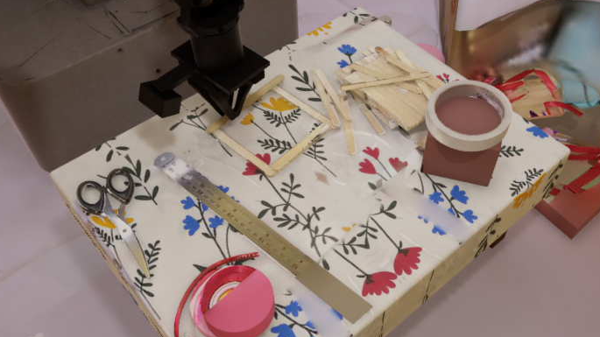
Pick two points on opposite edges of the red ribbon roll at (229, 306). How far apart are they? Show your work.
Actual size: about 7.0 cm
Edge pixels: (203, 315), (273, 292)
Size in the image = sqrt((273 - 203)^2 + (315 - 292)^2) = 74 px
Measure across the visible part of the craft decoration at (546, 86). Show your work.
Actual size: about 8.1 cm
Edge pixels: (545, 70), (548, 117)
Size in the image = sqrt((548 - 545)^2 + (117 - 70)^2) = 47 px
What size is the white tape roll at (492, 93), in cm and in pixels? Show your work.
Actual size: about 9.2 cm
Edge pixels: (427, 107), (509, 123)
Size in the image = sqrt((509 - 427)^2 + (123 - 107)^2) = 84 px
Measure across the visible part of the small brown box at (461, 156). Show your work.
Actual size: about 8.2 cm
Edge pixels: (424, 149), (495, 163)
Size in the image = sqrt((495 - 424)^2 + (163 - 149)^2) = 72 px
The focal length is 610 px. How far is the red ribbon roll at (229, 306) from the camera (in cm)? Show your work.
Depth = focal length * actual size / size in the image = 610 * 7.0 / 74 = 57.7 cm
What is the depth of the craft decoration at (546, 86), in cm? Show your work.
Depth = focal length * actual size / size in the image = 610 * 8.1 / 47 = 105.1 cm
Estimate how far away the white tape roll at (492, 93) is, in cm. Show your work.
Depth = focal length * actual size / size in the image = 610 * 9.2 / 84 = 66.8 cm
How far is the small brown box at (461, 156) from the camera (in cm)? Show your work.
Depth = focal length * actual size / size in the image = 610 * 8.2 / 72 = 69.5 cm
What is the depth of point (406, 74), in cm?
80.7
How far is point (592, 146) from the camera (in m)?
1.025
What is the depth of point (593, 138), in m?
1.045
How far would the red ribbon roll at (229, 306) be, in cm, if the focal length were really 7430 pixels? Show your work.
Depth = focal length * actual size / size in the image = 7430 * 7.0 / 74 = 702.8 cm
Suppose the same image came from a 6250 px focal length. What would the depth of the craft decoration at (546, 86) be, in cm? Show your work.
Depth = focal length * actual size / size in the image = 6250 * 8.1 / 47 = 1077.1 cm
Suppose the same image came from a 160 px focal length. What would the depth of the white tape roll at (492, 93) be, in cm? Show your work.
Depth = focal length * actual size / size in the image = 160 * 9.2 / 84 = 17.5 cm
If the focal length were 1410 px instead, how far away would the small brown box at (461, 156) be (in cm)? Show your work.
Depth = focal length * actual size / size in the image = 1410 * 8.2 / 72 = 160.6 cm
